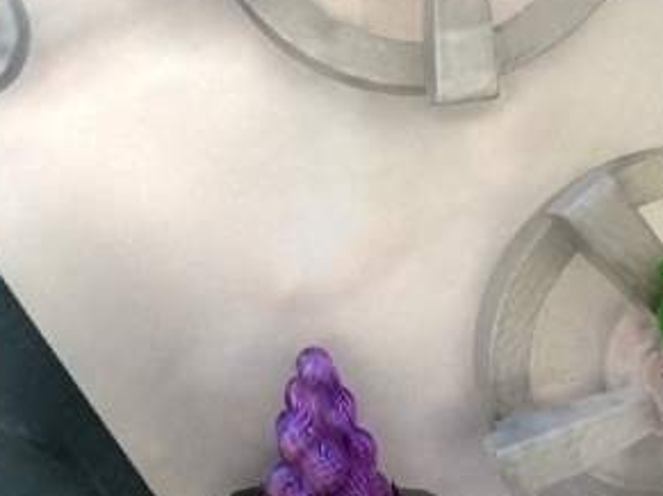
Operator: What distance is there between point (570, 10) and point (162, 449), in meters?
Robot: 0.18 meters
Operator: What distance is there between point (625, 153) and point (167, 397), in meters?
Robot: 0.17 meters
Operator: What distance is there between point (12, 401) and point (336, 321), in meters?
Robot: 0.15 meters
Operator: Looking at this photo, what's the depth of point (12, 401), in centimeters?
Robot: 20 centimeters
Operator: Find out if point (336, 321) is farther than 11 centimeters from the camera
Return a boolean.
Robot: true
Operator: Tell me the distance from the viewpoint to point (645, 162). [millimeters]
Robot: 146 millimeters
